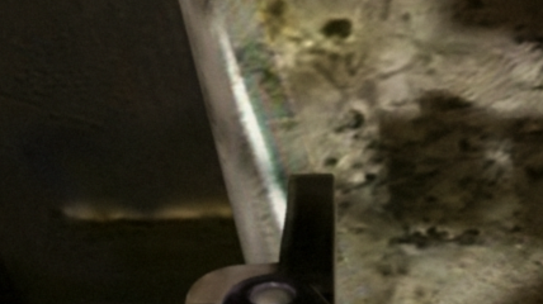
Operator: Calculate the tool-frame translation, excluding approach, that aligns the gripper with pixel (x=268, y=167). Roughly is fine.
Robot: It's 5 centimetres to the left and 4 centimetres down.
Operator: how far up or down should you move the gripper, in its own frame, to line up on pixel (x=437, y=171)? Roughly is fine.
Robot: For the arm to point straight at pixel (x=437, y=171), its up/down shift in the tool frame is 4 centimetres down.
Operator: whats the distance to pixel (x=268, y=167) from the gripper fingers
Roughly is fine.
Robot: My estimate: 14 centimetres.
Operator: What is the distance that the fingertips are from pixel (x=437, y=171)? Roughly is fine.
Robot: Pixel (x=437, y=171) is 13 centimetres away.
